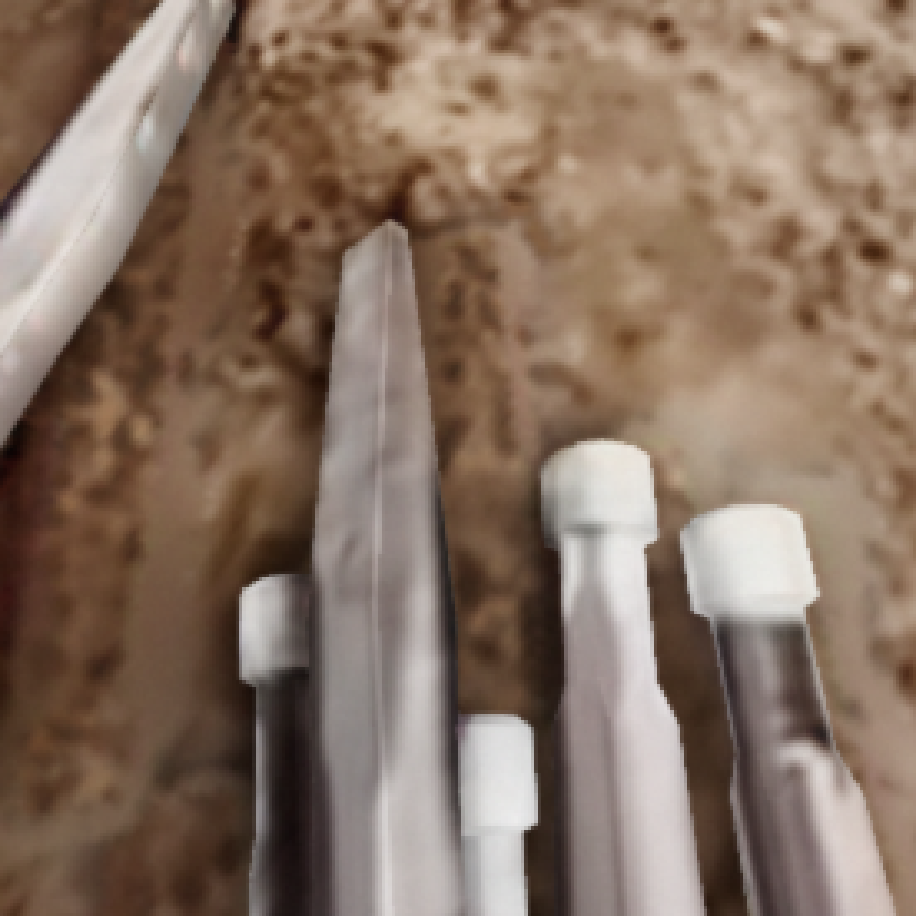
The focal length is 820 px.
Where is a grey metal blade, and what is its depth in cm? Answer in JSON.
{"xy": [399, 708], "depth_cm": 11.9}
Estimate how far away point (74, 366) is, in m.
0.17
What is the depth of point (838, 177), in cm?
18.7
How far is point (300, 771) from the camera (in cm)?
12.6
